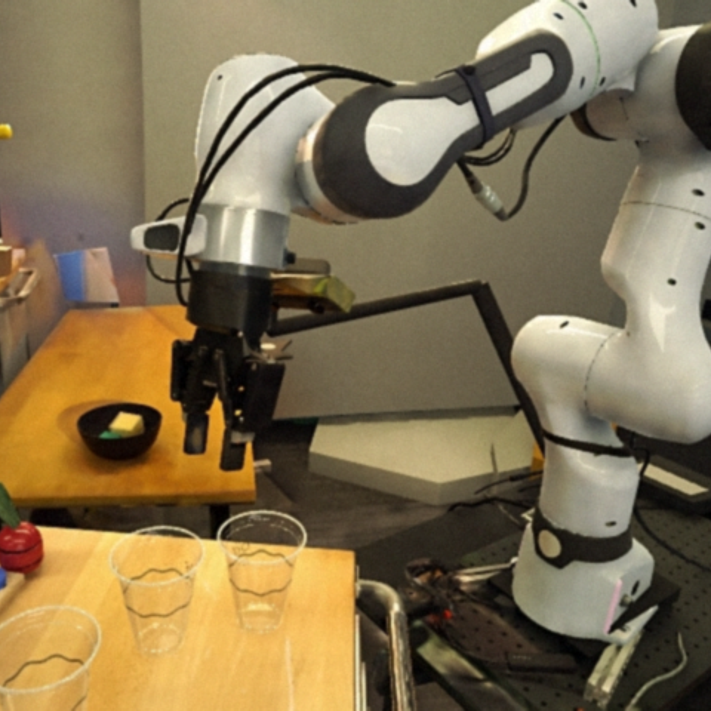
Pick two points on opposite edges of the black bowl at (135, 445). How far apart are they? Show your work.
Real size ≈ 15.4 cm
Edge pixels: (78, 431), (158, 431)
Size in the image = 158 - 78 = 80 px
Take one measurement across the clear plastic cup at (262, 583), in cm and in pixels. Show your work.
Real size ≈ 12.8 cm
Edge pixels: (262, 511), (262, 633)
Size in the image = 633 - 511 = 122 px
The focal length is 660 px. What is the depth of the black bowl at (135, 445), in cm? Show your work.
Distance = focal length * real size / size in the image = 660 * 15.4 / 80 = 127.0 cm
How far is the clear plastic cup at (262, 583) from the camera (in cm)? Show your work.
Distance = focal length * real size / size in the image = 660 * 12.8 / 122 = 69.2 cm
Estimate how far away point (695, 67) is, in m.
0.628
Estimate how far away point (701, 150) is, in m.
0.704
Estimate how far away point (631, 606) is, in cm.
85.0
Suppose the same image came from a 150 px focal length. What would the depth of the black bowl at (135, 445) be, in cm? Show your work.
Distance = focal length * real size / size in the image = 150 * 15.4 / 80 = 28.9 cm
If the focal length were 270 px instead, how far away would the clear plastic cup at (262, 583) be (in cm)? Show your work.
Distance = focal length * real size / size in the image = 270 * 12.8 / 122 = 28.3 cm
